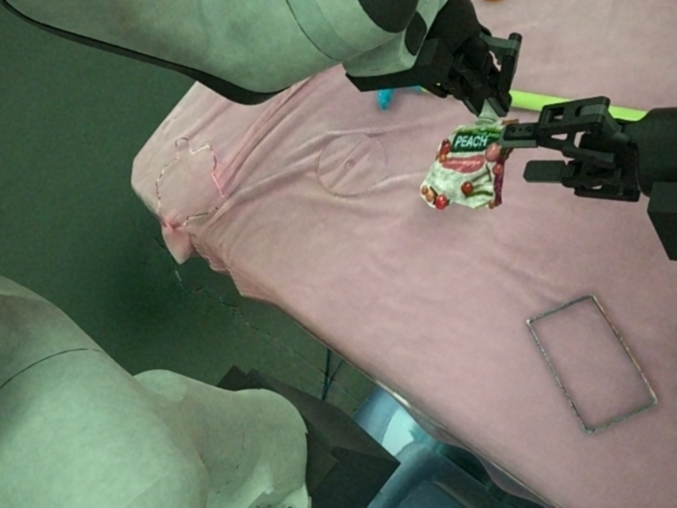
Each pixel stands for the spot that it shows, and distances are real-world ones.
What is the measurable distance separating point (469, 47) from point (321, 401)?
602 millimetres

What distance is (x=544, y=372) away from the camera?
2.167 feet

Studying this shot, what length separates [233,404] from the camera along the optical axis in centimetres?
58.7

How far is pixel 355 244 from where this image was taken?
77.5 cm

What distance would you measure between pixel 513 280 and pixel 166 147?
52.6cm

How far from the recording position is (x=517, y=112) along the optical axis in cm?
77.5

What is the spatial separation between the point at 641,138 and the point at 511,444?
1.078 feet

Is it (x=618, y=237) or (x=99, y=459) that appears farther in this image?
(x=618, y=237)

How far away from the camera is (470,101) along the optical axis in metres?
0.648

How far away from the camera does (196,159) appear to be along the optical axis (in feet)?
2.927

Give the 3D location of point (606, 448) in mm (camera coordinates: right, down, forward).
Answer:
(265, 192, 619)

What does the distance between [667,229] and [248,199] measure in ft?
1.717

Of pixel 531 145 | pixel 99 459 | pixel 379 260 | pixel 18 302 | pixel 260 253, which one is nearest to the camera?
pixel 99 459

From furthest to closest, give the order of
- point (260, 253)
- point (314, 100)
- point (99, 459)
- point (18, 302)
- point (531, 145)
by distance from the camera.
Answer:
point (314, 100), point (260, 253), point (531, 145), point (18, 302), point (99, 459)

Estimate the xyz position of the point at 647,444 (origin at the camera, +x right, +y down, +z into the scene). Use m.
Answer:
(0.301, 0.186, 0.610)

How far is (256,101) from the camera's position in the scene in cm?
49.2

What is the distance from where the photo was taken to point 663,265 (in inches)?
26.15

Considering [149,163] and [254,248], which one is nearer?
[254,248]

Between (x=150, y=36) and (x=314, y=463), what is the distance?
478mm

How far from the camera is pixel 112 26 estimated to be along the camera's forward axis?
0.343 meters

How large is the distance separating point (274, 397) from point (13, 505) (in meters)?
0.383

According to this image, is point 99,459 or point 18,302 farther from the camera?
point 18,302

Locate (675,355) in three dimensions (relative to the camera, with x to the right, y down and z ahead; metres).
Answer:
(0.340, 0.103, 0.630)
